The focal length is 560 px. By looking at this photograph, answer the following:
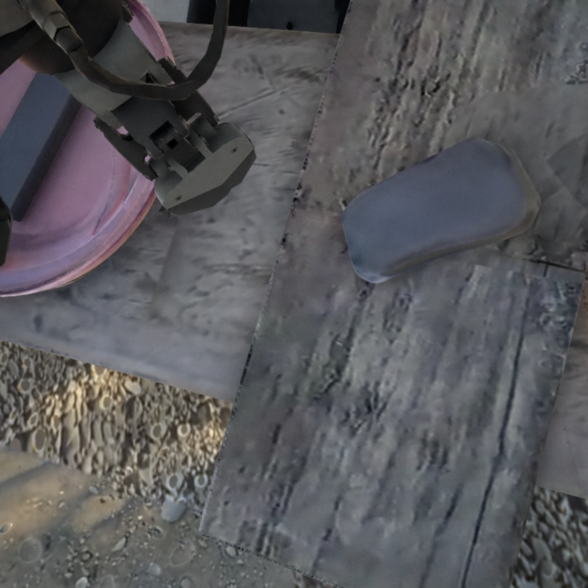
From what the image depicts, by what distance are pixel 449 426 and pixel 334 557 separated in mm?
113

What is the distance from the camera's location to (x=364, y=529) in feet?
1.180

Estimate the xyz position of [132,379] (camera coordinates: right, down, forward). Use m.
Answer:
(-0.369, 0.195, 1.277)

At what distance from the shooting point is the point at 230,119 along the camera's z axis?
1.553ft

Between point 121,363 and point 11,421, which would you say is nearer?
point 121,363

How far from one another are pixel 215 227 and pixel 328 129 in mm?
122

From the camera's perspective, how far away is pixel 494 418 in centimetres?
35.7

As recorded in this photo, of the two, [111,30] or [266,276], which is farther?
[266,276]

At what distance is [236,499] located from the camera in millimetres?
378

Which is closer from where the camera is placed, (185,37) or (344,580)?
(344,580)

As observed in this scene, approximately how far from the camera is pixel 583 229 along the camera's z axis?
1.199 feet

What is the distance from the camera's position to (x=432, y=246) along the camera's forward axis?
35.4 cm

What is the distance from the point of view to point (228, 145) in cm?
29.3

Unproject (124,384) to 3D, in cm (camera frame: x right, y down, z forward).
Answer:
(-38.9, 20.8, 127.9)

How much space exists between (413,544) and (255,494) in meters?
0.107

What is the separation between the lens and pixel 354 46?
417 mm

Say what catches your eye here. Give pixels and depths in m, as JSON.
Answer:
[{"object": "grey whetstone", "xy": [434, 207], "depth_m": 0.358}]

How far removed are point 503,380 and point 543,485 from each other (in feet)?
0.259
